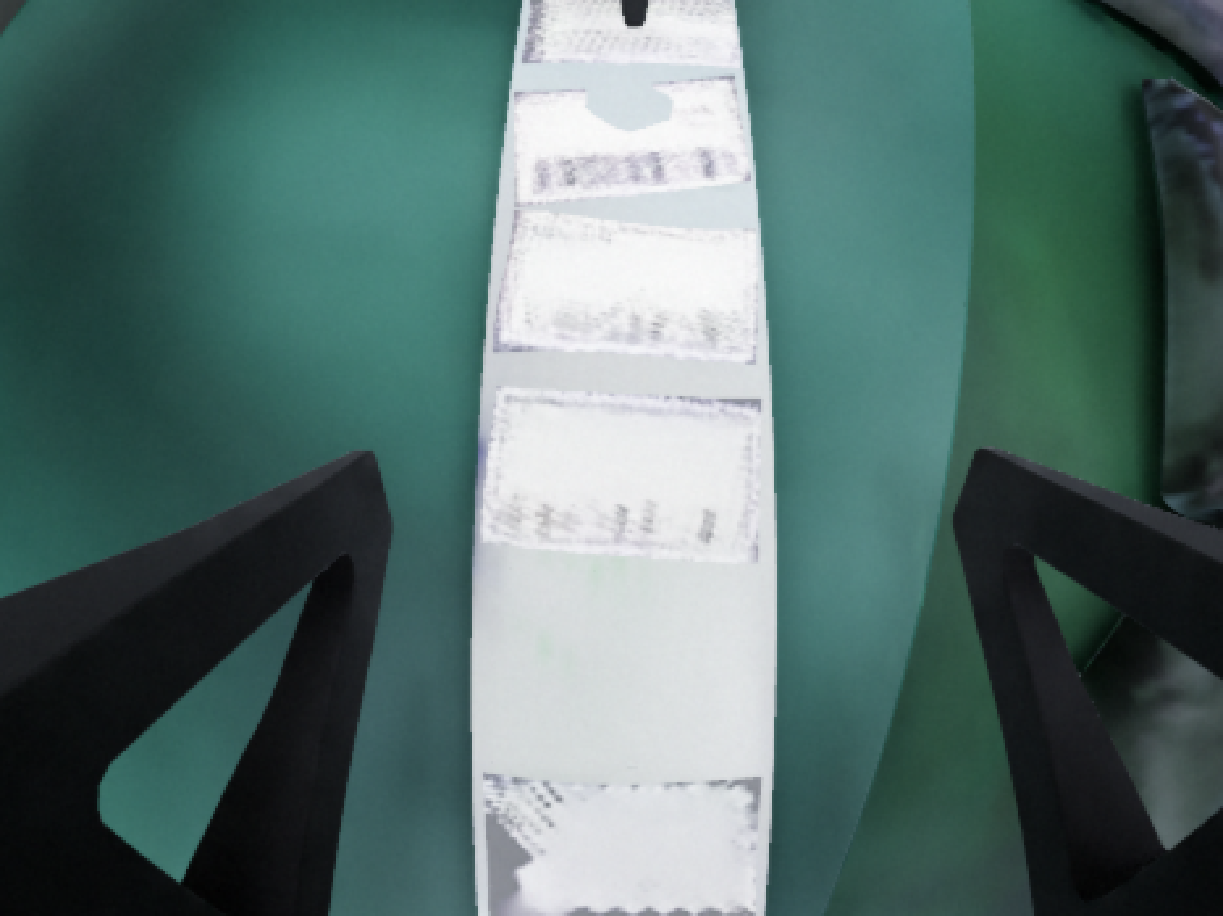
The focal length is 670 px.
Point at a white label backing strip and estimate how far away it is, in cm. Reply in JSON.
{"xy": [544, 662], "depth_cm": 12.6}
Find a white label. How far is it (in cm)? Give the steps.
Position in the image: (547, 497)
Edge pixels: (485, 468), (757, 482)
Size in the image = √((757 − 485)² + (482 − 468)²) = 272 px
Real size ≈ 5.6 cm
Depth = focal length × real size ÷ size in the image = 670 × 5.6 ÷ 272 = 13.8 cm
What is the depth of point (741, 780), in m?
0.12
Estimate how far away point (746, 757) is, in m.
0.12
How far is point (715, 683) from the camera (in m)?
0.12
